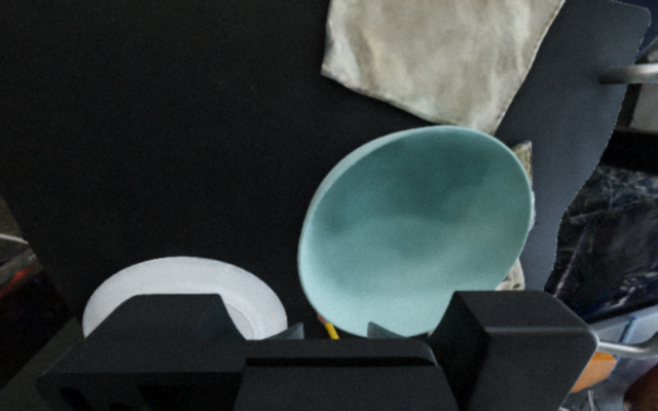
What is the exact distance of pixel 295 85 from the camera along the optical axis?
18.0 cm

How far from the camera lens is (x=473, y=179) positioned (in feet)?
0.662

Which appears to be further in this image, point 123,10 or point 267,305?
point 267,305

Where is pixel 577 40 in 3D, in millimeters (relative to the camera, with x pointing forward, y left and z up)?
(199, -204, 135)

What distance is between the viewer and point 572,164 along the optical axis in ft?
0.812

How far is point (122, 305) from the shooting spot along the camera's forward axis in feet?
0.155

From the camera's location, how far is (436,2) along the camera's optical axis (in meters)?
0.168

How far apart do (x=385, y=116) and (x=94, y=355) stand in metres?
0.205

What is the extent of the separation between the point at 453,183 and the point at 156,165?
246 mm

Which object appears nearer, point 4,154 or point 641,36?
point 4,154

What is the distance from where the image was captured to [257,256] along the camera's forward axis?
0.232 m

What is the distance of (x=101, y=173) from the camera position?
18.2 cm

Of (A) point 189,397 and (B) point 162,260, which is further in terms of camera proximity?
(B) point 162,260

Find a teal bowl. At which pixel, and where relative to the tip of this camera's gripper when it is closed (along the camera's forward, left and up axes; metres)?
(377, 248), offset (0.096, -0.046, 0.032)

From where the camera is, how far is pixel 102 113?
0.168 meters

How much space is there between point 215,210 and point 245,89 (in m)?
0.100

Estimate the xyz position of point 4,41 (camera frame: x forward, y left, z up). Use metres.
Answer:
(0.146, 0.195, 0.099)

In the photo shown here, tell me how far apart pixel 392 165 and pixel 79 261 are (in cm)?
28.0
